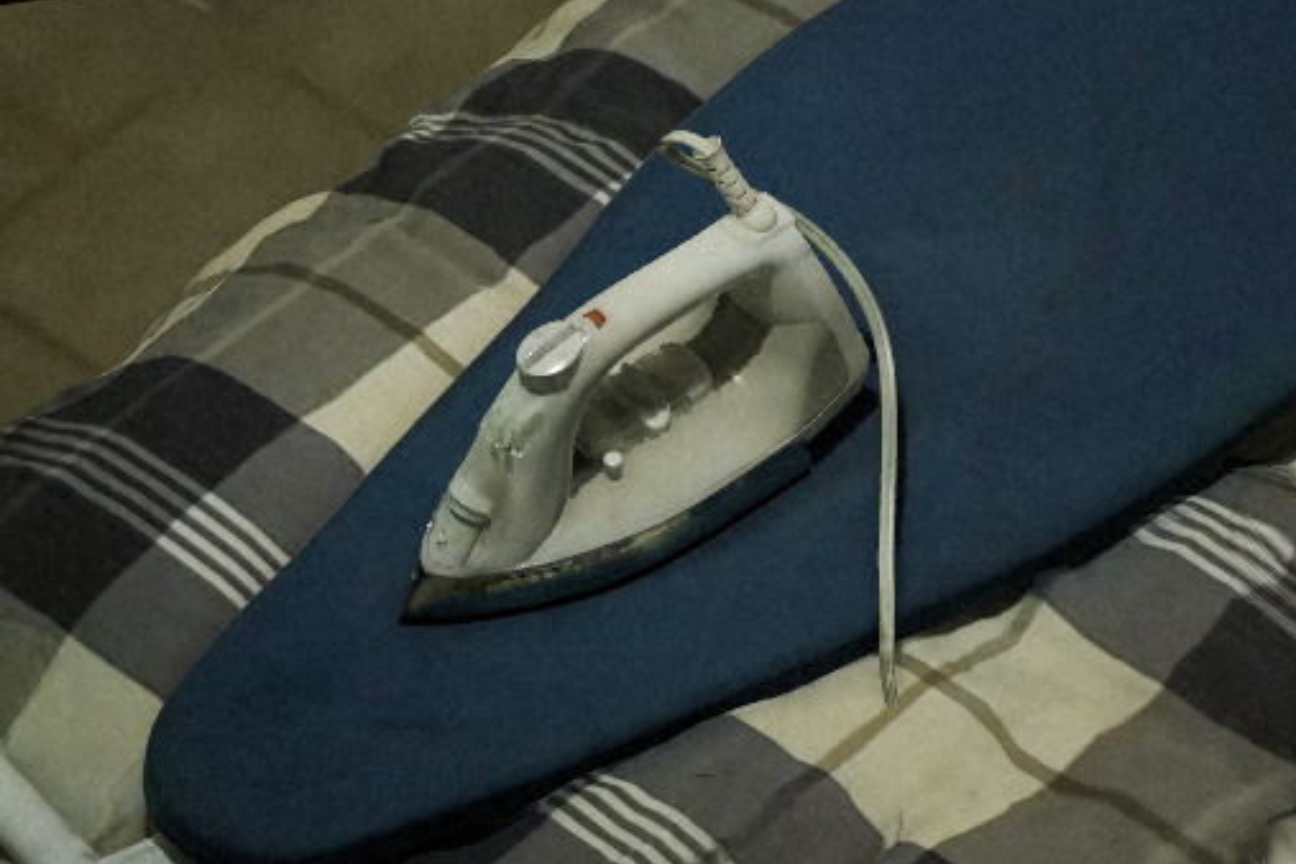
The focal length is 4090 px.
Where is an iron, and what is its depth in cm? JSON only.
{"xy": [645, 400], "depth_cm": 192.5}
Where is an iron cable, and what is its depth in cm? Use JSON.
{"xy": [888, 504], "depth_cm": 193.6}
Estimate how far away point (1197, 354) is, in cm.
201.5
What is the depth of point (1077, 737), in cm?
190.0
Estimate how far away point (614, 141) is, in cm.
214.6
